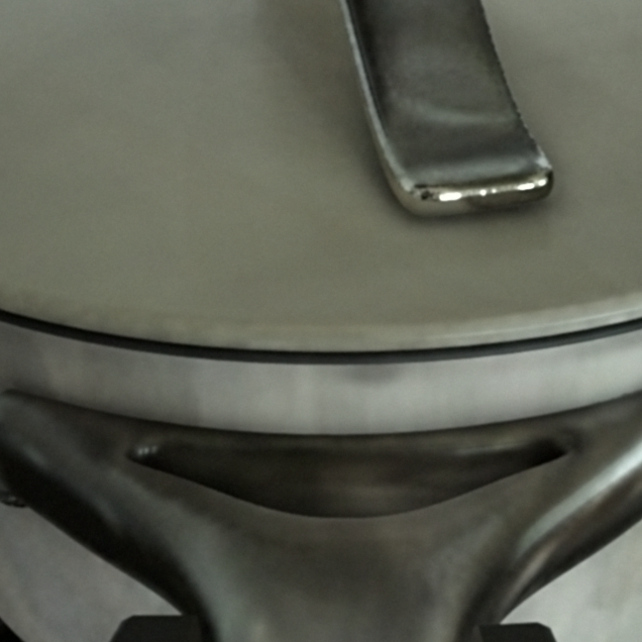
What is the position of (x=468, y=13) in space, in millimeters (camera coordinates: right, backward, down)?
(22, -142, -45)

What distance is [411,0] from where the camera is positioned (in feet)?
0.465

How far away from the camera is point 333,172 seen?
0.134 metres

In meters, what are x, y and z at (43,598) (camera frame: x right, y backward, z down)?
(-0.046, -0.158, 0.046)

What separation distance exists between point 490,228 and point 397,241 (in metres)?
0.012

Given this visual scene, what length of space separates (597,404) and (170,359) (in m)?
0.052

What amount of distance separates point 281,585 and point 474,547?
0.068 feet

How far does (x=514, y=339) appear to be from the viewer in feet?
0.349

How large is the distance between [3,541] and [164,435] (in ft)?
0.176

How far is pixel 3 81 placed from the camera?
6.43 inches

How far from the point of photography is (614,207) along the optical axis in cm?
12.4

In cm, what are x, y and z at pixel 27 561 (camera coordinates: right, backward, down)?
(-4.6, -15.3, 3.8)

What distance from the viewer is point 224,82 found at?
160mm

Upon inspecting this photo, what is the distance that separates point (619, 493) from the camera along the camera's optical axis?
0.112m

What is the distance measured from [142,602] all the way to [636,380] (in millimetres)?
79

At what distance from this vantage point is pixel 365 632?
0.293ft

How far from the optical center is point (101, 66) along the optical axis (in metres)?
0.167

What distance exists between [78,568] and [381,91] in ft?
0.272
